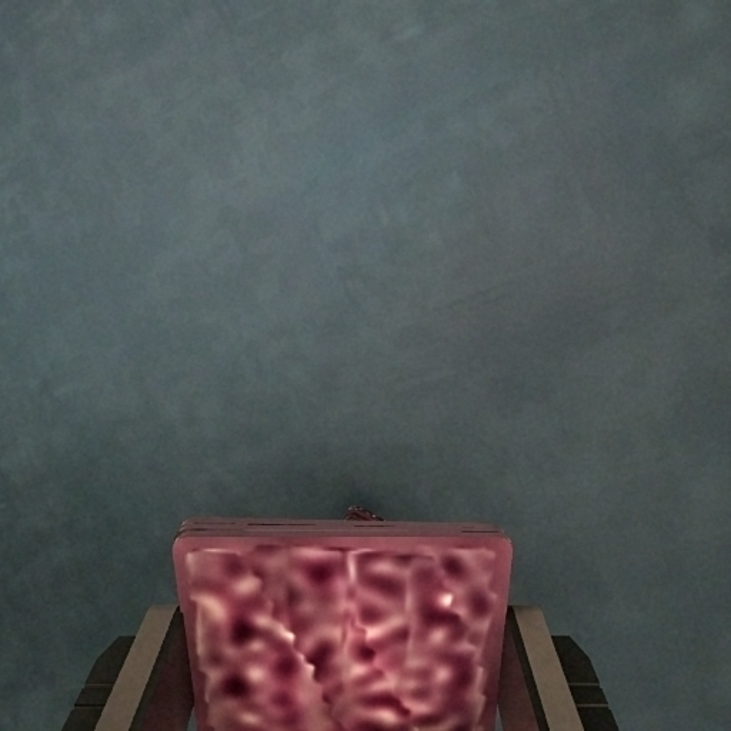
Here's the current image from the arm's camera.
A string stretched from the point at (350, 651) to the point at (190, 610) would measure 3.1 cm.
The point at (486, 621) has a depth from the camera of 11.6 cm.
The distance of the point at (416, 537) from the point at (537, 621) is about 2.8 cm.
